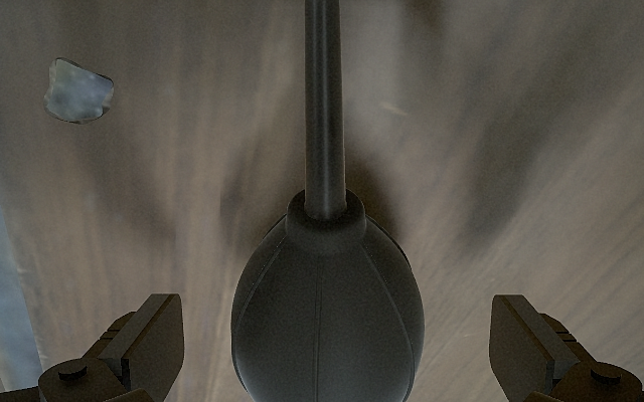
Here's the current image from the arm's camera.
Homework: in the wrist camera image, how far above or below the gripper axis is the surface at (220, 260) (centimeters)?
Up: 1 cm.
Give the distance from the end effector fingertips to the surface at (158, 251). I need it in centimeters.
Approx. 6 cm.
How big is the sideways gap from the hand to the surface at (220, 260), and which way (centimeters)?
Left: 4 cm.
how much distance between gripper fingers and the surface at (536, 271)
I need it in centimeters.
Approx. 7 cm.
How far into the scene is the surface at (220, 260), counting from the camera (centimeters)?
Approx. 17 cm.
